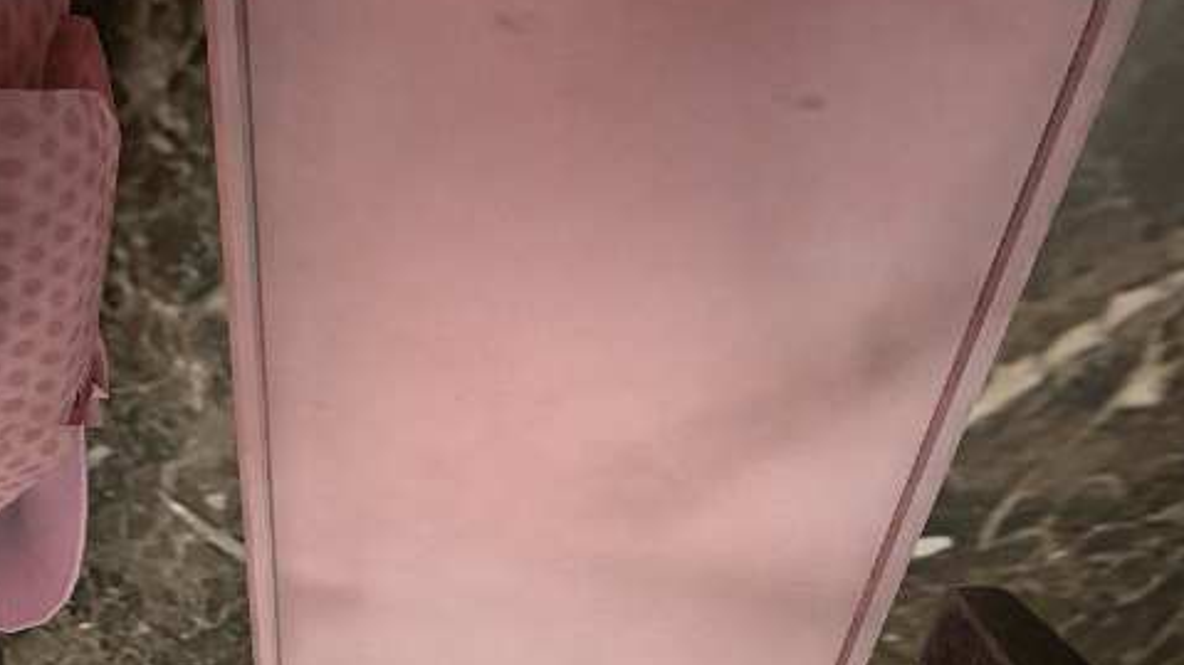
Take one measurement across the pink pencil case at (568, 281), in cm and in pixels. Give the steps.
True size ≈ 8.9 cm
Edge pixels: (225, 281), (1025, 281)
Size in pixels = 1025 - 225 = 800 px
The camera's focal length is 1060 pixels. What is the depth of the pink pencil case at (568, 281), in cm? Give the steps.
Depth = focal length · true size / size in pixels = 1060 · 8.9 / 800 = 11.8 cm
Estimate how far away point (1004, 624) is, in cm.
9.3
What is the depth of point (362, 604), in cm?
14.8
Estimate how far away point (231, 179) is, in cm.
11.2
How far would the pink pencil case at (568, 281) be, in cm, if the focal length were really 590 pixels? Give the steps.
Depth = focal length · true size / size in pixels = 590 · 8.9 / 800 = 6.6 cm
